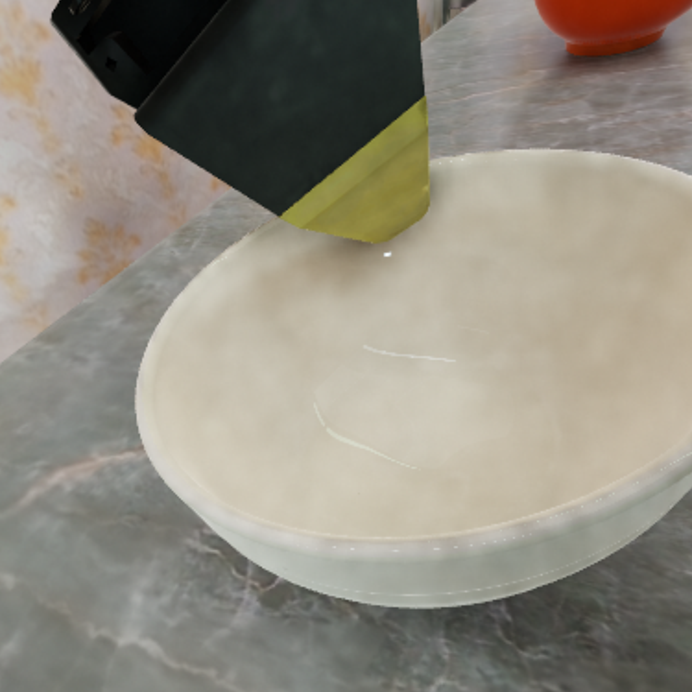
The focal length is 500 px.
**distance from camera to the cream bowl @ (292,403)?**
0.149 meters.

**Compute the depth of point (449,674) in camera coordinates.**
0.110 meters.

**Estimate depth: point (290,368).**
0.152 meters.

